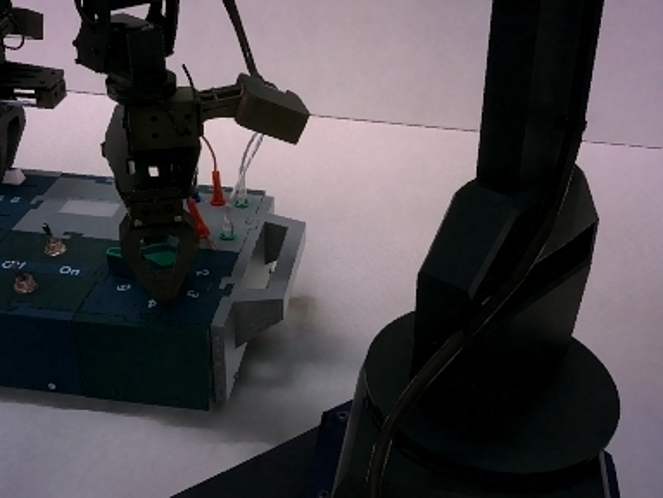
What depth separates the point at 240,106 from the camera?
1.758 ft

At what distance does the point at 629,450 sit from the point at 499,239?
36.3cm

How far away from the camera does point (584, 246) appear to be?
1.227 ft

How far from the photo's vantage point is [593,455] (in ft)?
1.122

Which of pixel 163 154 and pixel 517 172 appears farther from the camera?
pixel 163 154

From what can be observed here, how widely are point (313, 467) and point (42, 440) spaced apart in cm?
26.0

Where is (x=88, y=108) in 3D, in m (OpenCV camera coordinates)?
(-0.347, -0.201, 1.109)

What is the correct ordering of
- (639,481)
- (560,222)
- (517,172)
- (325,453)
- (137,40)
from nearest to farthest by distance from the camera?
1. (517,172)
2. (560,222)
3. (325,453)
4. (137,40)
5. (639,481)

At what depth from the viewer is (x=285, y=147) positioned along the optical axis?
1.021 m

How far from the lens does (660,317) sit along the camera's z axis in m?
0.736

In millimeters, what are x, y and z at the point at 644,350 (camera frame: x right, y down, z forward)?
(278, 90, 694)

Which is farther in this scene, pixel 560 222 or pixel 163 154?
pixel 163 154

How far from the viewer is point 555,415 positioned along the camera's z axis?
361 millimetres

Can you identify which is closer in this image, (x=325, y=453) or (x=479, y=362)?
(x=479, y=362)

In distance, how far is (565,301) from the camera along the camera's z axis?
0.367 m

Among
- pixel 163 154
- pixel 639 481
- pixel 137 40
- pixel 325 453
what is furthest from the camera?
pixel 639 481

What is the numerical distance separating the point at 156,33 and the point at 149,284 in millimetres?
173

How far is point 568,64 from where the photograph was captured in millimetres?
304

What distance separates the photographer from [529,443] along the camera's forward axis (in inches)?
13.60

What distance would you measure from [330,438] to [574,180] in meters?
0.201

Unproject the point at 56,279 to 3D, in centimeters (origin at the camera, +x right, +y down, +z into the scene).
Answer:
(-21.5, 2.4, 60.3)

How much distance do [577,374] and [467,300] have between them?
0.115 meters

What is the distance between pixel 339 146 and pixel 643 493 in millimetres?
605
